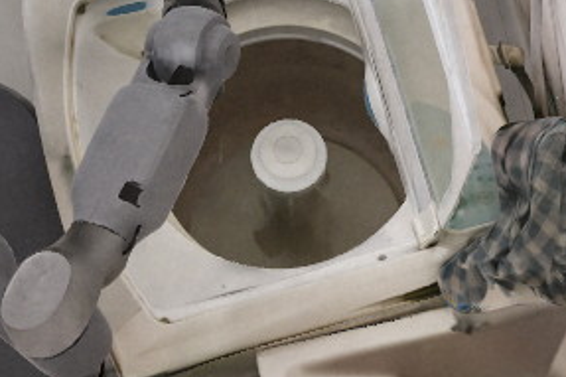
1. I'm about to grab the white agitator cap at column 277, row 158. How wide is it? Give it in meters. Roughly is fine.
~0.1 m
